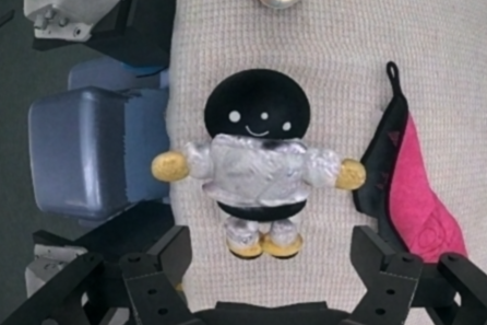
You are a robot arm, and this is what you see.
> How far should the end effector advance along its axis to be level with point (50, 146)? Reply in plain English.
Around 0.151 m to go.
> Which is nearer to the fingers' tips: point (51, 160) or point (290, 215)? Reply in plain English.
That's point (290, 215).
> Which horizontal and vertical shift centers the end effector on point (50, 146)? Reply in plain English.
About 0.341 m left and 0.045 m up.
